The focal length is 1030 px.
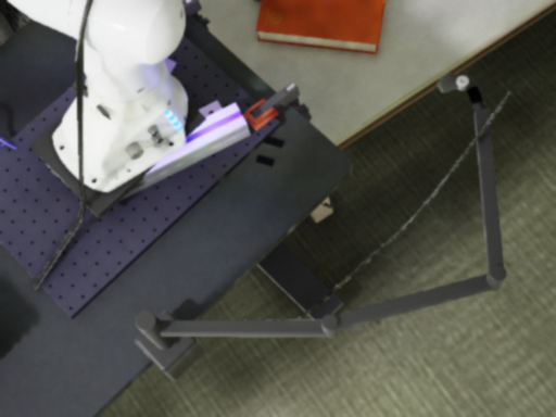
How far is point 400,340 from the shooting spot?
2292mm

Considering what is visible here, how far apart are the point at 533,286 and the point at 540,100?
1.500ft

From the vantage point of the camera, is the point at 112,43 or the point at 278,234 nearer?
the point at 112,43

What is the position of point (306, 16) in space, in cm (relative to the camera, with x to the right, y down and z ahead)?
(5.7, -37.8, 202.4)

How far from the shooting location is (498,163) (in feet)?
7.884

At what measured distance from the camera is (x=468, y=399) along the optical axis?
2237 millimetres

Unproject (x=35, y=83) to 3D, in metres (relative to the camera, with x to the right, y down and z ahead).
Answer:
(-0.414, -0.214, 1.748)

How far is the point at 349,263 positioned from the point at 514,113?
538mm

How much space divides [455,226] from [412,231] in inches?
3.95

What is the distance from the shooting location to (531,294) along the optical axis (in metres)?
2.297

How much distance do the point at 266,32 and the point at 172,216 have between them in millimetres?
552

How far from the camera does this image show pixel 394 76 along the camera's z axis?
79.20 inches

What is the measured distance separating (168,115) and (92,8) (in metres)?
0.308

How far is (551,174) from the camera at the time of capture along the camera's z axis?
2383 millimetres

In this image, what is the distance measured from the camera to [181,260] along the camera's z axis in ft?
5.309

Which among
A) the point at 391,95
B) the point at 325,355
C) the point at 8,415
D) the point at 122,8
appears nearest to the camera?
the point at 122,8

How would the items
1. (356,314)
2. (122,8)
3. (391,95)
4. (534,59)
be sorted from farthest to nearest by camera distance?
(534,59) > (391,95) > (356,314) > (122,8)

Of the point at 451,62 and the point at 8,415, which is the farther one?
the point at 451,62

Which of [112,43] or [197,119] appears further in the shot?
[197,119]

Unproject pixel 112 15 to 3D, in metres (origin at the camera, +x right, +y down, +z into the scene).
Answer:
(-0.204, -0.238, 1.265)

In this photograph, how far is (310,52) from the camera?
2046 mm

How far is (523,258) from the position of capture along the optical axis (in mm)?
2325

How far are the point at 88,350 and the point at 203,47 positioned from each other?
21.43 inches
